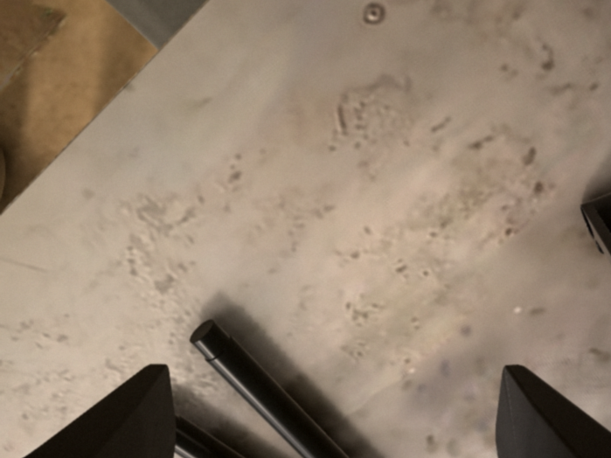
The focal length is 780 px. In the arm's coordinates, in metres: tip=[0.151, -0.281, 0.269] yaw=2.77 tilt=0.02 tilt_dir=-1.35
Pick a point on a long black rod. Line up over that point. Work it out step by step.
Long black rod: pixel (274, 410)
Spot straight below the gripper: (342, 31)
Error right in the image ~ -0.032 m
Error up in the image ~ -0.187 m
Image right, in the arm's axes = (cos(yaw), sin(yaw)) = (cos(2.77), sin(2.77)) = (-0.932, 0.363)
Image up, in the arm's axes = (-sin(yaw), cos(yaw)) = (-0.363, -0.932)
Move = error right * image right + error up * image up = -0.032 * (-0.932, 0.363) + (-0.187) * (-0.363, -0.932) = (0.098, 0.163) m
Target = tip + move = (0.151, -0.281) + (0.098, 0.163) = (0.249, -0.118) m
Distance to move = sqrt(0.098**2 + 0.163**2) = 0.190 m
Lined up to begin with (within 0.02 m)? 0.190 >= 0.02, so no
